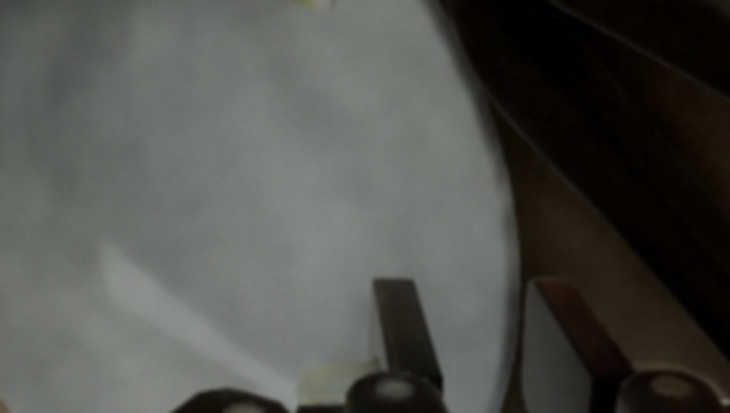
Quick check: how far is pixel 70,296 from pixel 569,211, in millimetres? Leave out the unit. 137
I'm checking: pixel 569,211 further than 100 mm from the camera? Yes
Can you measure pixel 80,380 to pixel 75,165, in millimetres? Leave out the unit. 57
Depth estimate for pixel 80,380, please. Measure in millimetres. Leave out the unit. 261
